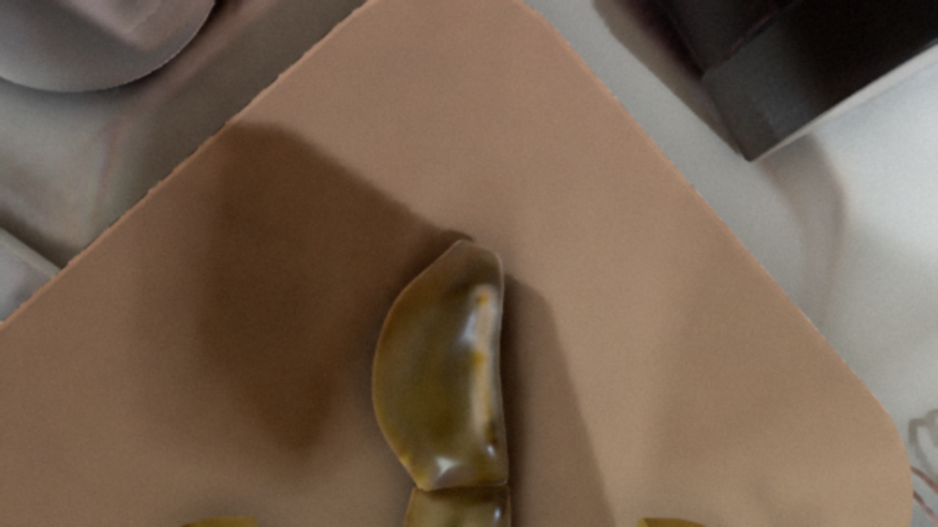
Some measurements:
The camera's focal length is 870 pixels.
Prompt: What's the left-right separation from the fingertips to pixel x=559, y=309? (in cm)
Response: Right 1.3 centimetres.

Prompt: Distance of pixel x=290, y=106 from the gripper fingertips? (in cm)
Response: 5.3 centimetres.

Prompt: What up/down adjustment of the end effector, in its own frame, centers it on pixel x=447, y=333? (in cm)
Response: Up 1.9 centimetres.

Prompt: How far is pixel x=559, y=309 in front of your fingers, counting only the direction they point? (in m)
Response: 0.020 metres.

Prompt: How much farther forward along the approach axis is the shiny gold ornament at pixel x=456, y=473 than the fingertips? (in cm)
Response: 0.7 centimetres.

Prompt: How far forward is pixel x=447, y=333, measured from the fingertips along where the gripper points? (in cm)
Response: 1.2 centimetres.

